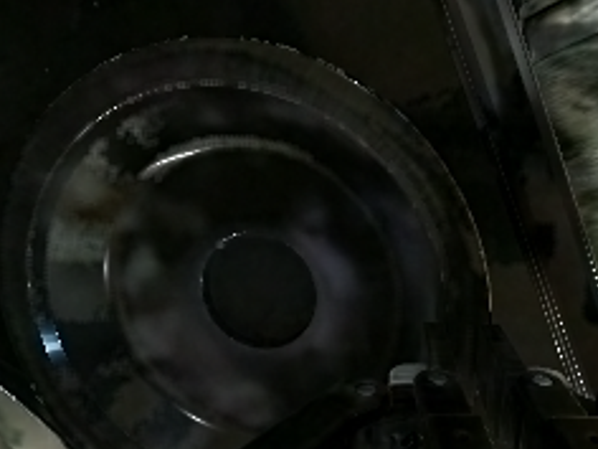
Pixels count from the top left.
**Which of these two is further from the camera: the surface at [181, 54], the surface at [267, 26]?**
the surface at [267, 26]

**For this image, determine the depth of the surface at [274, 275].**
0.211 m

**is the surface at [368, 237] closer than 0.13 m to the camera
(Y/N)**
N

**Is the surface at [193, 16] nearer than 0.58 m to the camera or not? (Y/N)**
Y

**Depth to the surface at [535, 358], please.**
0.224 m

